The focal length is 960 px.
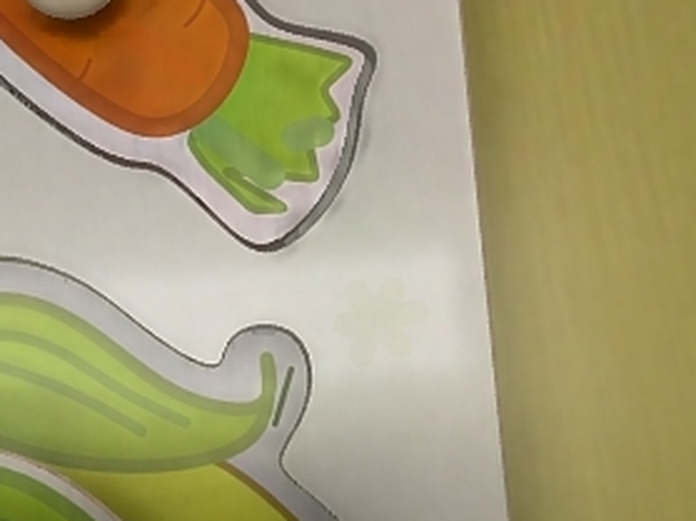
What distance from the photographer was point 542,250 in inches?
5.18

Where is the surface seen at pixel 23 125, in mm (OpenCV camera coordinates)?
(-41, -17, 117)

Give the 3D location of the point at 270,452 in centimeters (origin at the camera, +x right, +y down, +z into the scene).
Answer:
(-1.0, 2.4, 11.8)

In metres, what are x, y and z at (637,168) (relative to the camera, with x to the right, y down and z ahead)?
(0.038, -0.012, 0.136)

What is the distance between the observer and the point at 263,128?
0.397ft

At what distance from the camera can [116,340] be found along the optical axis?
117mm

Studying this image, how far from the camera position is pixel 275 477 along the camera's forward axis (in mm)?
117

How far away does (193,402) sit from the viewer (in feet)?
0.385

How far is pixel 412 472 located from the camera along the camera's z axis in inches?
4.57

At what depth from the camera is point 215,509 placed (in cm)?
11.5

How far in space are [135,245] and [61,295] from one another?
0.039 ft

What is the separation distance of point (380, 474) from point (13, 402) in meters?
0.046

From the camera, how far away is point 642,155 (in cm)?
13.6

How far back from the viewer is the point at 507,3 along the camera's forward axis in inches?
5.43

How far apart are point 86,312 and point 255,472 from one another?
0.029m
